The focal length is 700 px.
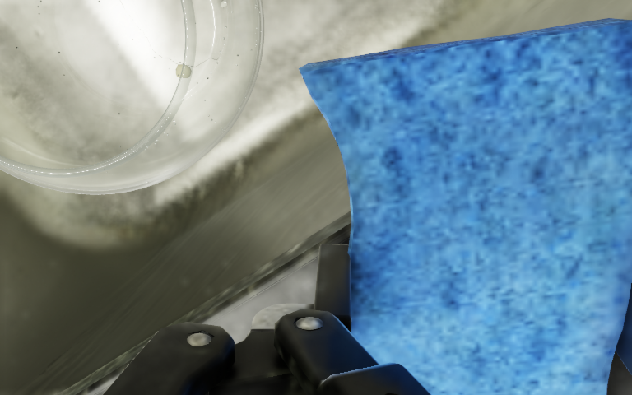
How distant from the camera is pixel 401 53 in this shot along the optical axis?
147 mm

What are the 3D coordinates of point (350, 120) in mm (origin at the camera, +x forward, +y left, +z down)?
(147, -7, -16)

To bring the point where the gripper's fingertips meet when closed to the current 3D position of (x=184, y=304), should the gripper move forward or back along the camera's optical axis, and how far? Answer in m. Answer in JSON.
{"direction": "forward", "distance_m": 0.039}

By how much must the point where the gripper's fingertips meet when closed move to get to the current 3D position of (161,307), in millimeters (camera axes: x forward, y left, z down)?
(53, 88, 15)

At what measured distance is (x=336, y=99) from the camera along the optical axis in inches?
5.75

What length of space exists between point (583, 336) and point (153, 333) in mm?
118

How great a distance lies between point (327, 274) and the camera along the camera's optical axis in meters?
0.147

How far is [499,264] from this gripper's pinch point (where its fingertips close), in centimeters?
1.8

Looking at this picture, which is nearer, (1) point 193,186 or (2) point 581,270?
(2) point 581,270

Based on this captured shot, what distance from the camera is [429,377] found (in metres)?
0.163

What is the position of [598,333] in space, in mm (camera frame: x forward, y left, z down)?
(156, -63, 30)

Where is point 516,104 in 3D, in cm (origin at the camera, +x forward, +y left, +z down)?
(14.3, -4.1, -1.9)

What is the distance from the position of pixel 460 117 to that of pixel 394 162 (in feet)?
0.054

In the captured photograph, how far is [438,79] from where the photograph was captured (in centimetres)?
14.3

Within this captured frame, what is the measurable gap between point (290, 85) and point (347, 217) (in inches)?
5.39

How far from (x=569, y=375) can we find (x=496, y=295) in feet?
0.087

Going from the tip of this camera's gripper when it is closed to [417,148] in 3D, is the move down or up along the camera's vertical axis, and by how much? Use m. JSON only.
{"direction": "up", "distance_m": 0.030}

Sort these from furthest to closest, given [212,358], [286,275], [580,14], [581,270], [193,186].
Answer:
[193,186], [580,14], [286,275], [581,270], [212,358]

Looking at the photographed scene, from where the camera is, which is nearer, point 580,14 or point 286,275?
point 286,275

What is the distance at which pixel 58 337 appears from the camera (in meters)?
0.245

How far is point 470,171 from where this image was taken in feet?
0.486

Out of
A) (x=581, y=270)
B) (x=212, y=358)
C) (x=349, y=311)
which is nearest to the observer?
(x=212, y=358)

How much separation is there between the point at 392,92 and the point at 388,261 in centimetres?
3.7

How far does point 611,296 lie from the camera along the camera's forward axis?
15.3cm

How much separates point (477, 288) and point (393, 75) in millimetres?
51

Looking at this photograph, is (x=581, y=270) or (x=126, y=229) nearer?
(x=581, y=270)

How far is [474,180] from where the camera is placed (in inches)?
5.85
